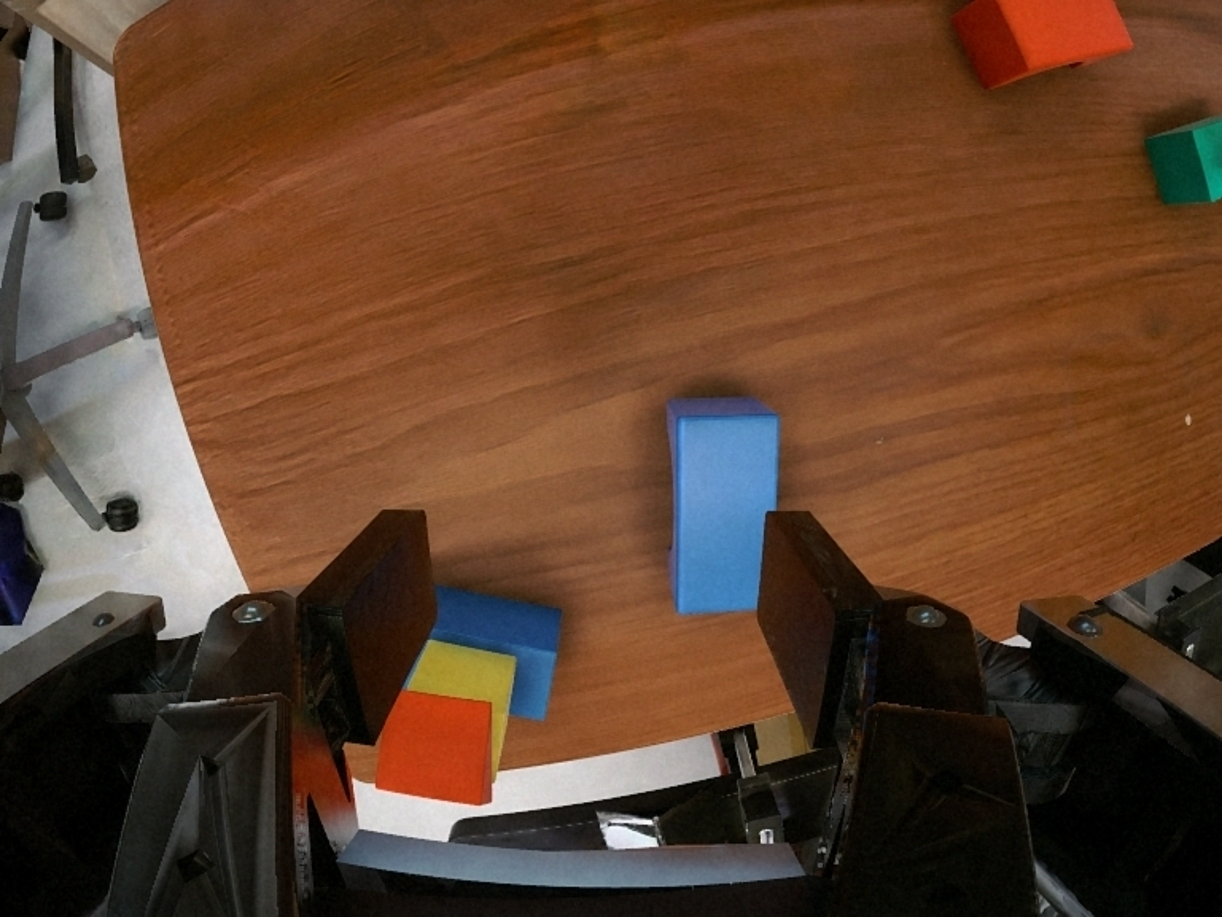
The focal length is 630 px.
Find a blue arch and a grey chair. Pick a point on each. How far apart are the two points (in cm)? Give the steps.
Blue arch: at (729, 551), depth ≈ 17.7 cm
Grey chair: at (42, 363), depth ≈ 76.8 cm
Gap in the image plane ≈ 103.9 cm
Depth gap = 76.8 − 17.7 = 59.1 cm
Total distance = √(gap in the image plane² + depth gap²) = √(103.9² + 59.1²) = 119.5 cm
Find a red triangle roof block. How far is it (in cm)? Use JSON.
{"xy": [428, 757], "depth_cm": 14.7}
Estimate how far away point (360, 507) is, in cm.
20.5
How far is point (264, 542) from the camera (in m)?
0.208
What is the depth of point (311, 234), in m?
0.180
